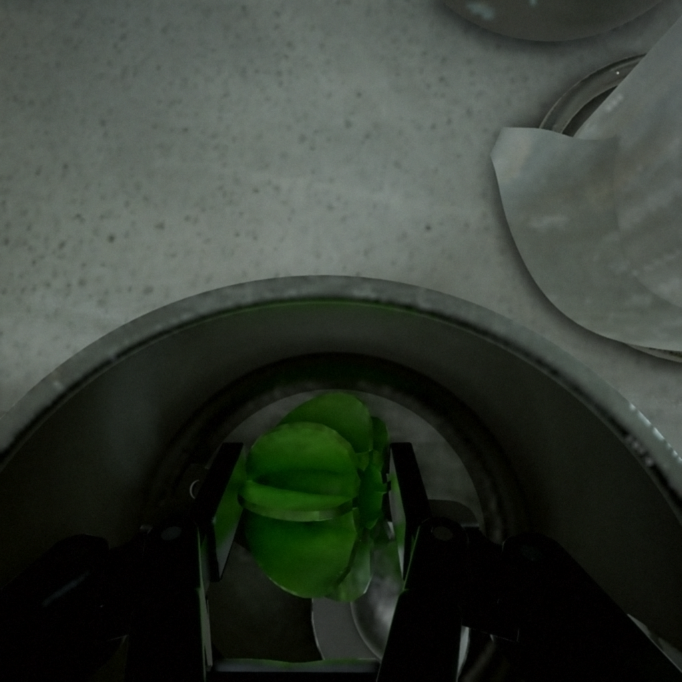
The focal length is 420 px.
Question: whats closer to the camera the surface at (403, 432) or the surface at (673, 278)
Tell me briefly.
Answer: Closer: the surface at (673, 278)

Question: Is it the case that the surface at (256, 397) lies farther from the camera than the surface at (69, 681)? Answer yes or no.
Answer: yes

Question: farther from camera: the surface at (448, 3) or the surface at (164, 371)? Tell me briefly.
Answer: Farther: the surface at (448, 3)

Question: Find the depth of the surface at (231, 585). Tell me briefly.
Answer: Depth: 17.4 cm.

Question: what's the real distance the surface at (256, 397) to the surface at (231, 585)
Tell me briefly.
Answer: Straight line: 7.8 cm.

